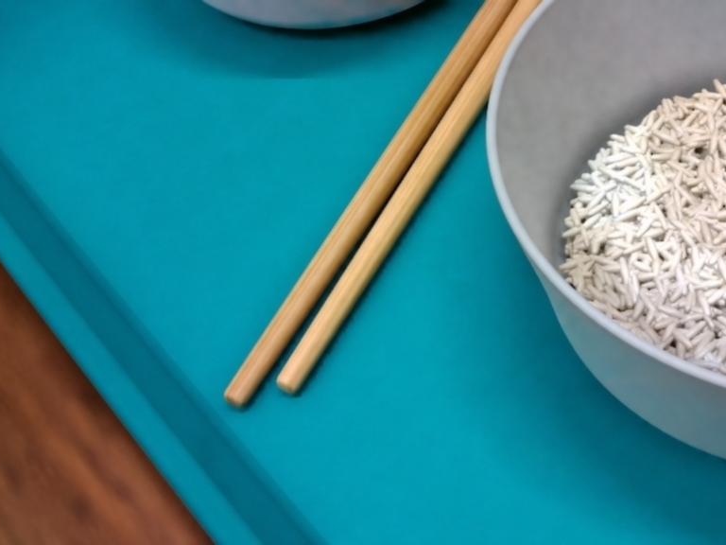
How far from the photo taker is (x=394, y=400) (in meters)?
0.23

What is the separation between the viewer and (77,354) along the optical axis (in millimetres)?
236

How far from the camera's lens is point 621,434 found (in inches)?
8.75

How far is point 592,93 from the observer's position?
24.4cm

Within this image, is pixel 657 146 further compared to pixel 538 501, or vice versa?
pixel 657 146

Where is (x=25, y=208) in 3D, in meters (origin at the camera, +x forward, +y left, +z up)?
(0.273, 0.080, 0.015)

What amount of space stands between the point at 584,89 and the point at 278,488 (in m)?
0.10

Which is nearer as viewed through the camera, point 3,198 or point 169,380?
point 169,380

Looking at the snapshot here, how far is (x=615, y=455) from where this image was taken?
0.721 ft

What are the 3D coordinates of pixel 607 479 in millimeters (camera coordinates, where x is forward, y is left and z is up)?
(217, -47, -39)

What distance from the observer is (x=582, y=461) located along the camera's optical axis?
0.22 meters

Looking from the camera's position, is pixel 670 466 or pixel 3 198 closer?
pixel 670 466

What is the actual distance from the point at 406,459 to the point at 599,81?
0.09 metres

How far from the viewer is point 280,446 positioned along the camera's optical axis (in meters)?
0.23

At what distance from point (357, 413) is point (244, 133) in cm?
8.6

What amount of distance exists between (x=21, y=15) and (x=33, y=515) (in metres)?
0.15

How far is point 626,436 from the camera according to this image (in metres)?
0.22

